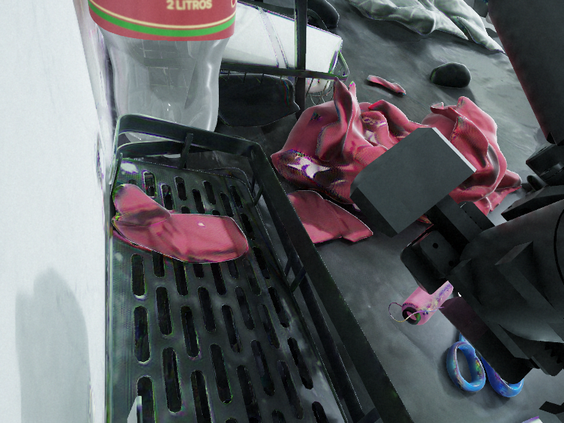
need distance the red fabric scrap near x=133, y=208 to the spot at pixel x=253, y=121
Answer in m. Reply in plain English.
The distance is about 0.204 m.
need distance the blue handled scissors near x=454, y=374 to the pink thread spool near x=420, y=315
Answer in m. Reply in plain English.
The distance is about 0.076 m.
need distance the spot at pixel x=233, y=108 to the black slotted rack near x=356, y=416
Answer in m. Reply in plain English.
The distance is about 0.337 m.
